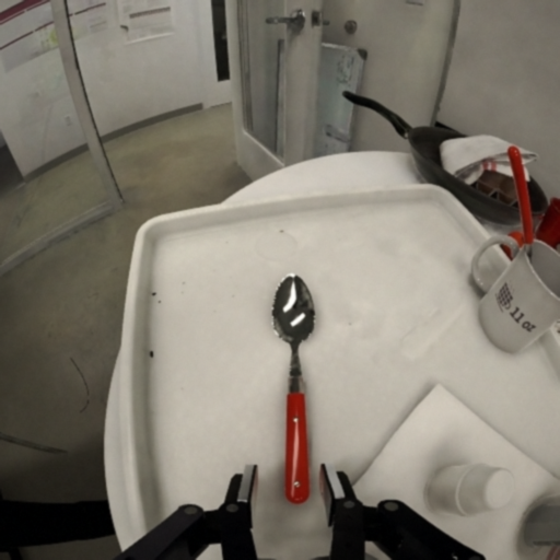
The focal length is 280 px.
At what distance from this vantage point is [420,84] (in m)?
0.66

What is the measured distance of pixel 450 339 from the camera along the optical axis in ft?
0.77

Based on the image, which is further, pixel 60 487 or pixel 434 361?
pixel 60 487

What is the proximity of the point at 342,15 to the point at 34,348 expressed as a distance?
2010 mm

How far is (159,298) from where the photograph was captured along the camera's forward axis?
268 mm

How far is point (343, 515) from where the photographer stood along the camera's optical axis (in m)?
0.09

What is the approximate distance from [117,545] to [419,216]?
1.25 metres

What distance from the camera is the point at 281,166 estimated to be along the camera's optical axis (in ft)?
3.96

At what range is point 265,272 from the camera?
288mm

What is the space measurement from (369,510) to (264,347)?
162 mm

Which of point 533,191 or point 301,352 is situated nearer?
point 301,352

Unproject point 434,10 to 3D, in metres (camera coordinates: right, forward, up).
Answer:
(0.461, 0.443, 0.803)

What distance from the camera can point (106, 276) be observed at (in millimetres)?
1234

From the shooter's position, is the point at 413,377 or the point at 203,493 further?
the point at 413,377

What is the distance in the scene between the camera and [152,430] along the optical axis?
0.18 metres

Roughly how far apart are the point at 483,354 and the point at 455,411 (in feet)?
0.27

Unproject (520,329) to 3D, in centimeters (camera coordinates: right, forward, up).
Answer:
(23.0, 19.1, -4.8)

